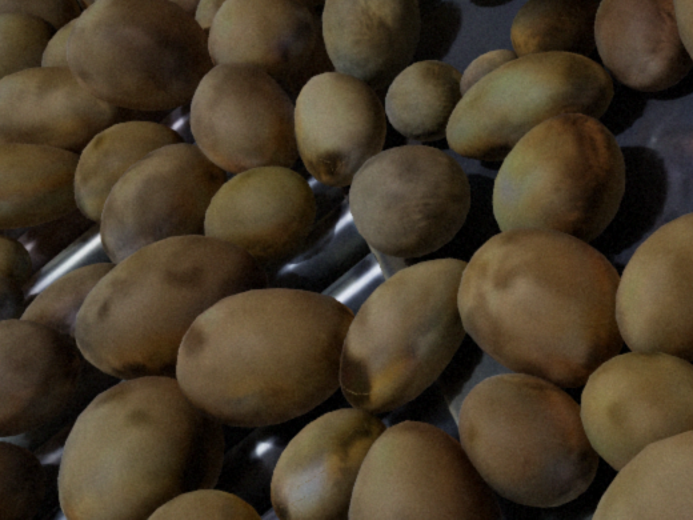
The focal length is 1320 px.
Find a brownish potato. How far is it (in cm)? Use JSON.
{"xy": [280, 371], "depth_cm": 35.4}
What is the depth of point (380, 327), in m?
0.35
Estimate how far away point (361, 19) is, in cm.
44.3
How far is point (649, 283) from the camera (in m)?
0.30
